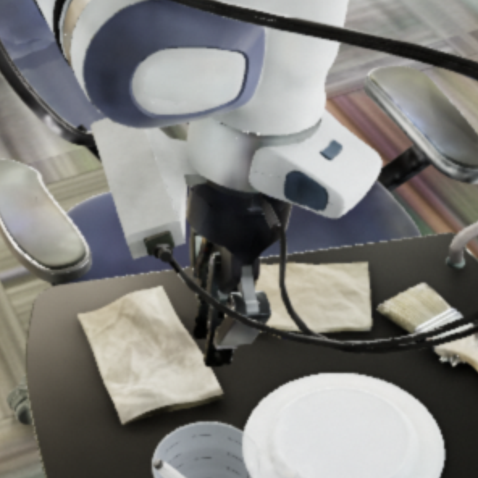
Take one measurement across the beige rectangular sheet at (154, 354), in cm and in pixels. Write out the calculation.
Actual size: about 10.4 cm
Endpoints: (101, 376), (192, 339)
Size in pixels = sqrt((192 - 101)^2 + (376 - 339)^2) = 98 px
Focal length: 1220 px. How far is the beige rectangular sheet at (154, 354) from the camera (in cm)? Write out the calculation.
Distance = focal length * actual size / size in pixels = 1220 * 10.4 / 98 = 129.5 cm
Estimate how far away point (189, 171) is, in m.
0.825
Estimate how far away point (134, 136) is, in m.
0.846
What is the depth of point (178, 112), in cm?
73.5
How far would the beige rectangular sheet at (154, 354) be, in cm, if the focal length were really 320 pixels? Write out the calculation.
Distance = focal length * actual size / size in pixels = 320 * 10.4 / 98 = 34.0 cm
